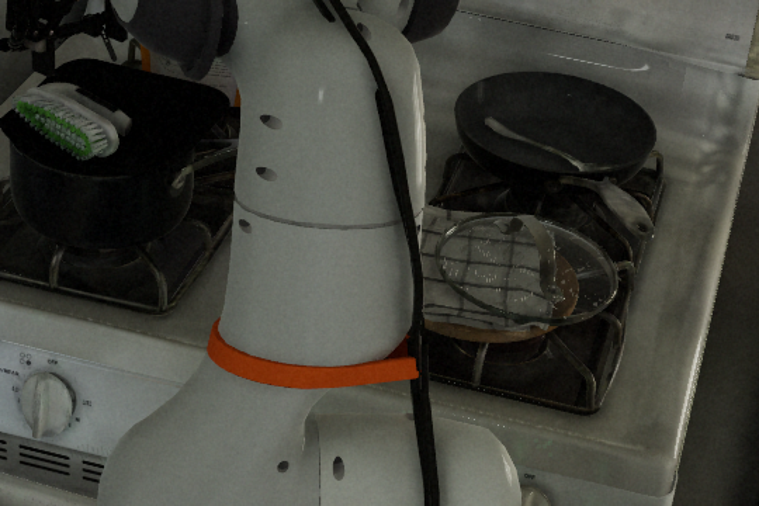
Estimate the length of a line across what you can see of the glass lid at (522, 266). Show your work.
Physical span ≈ 16.7 cm
Opposite edges: (442, 234), (611, 302)
Apparent span = √((611 - 442)² + (302 - 234)²) = 182 px
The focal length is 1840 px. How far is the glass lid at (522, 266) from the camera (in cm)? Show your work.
Distance = focal length · physical span / apparent span = 1840 · 16.7 / 182 = 168.8 cm
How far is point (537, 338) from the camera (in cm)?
166.3
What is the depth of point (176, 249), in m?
1.767
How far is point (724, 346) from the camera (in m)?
2.382
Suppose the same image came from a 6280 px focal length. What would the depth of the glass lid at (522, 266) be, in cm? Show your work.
Distance = focal length · physical span / apparent span = 6280 · 16.7 / 182 = 576.2 cm
